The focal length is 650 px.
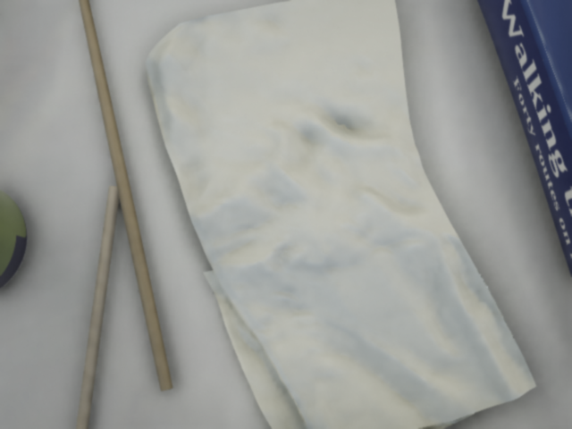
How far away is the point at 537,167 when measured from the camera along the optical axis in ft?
0.872

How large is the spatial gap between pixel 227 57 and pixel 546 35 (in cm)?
12.2

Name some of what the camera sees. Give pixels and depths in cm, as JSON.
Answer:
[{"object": "white napkin", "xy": [304, 231], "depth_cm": 25.3}, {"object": "wooden stick", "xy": [108, 116], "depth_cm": 28.3}, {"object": "chopstick", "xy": [83, 398], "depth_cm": 26.5}]

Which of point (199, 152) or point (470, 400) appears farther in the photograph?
point (199, 152)

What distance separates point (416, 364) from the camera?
251mm

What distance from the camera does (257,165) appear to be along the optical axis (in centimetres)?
26.0

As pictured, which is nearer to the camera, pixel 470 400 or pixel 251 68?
pixel 470 400

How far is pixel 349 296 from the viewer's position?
0.253m

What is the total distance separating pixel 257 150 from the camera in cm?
26.2

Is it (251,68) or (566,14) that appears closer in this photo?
(566,14)

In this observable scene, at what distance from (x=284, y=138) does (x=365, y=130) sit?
0.032m

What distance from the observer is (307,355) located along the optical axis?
0.848 feet

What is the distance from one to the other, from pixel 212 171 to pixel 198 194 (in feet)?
0.036

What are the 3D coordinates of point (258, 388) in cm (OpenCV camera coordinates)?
(-1.1, 7.0, 26.2)

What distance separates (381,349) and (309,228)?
0.180 ft

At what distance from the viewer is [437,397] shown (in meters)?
0.247

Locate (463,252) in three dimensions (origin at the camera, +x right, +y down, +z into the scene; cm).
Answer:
(6.6, 1.4, 24.3)

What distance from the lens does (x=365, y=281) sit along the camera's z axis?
251mm
